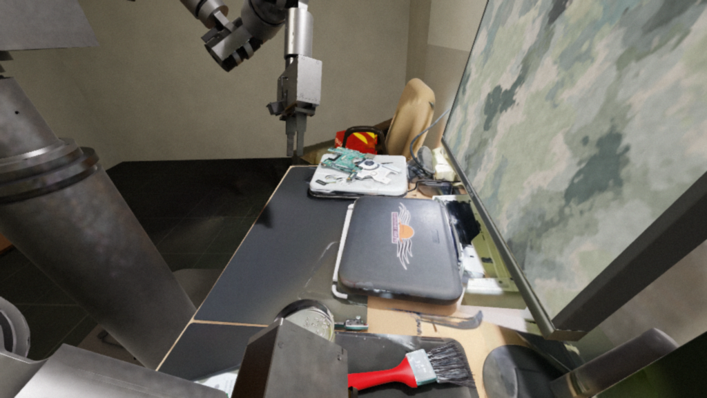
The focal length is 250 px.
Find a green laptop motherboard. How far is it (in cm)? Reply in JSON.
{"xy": [345, 156], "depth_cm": 76.3}
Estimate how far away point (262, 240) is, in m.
0.538
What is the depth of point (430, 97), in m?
0.854
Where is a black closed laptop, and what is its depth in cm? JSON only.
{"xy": [389, 260], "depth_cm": 42.5}
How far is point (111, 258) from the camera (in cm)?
47.7
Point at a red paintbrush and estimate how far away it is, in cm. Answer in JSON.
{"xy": [440, 369], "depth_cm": 30.5}
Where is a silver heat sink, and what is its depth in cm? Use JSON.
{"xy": [368, 168], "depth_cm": 69.4}
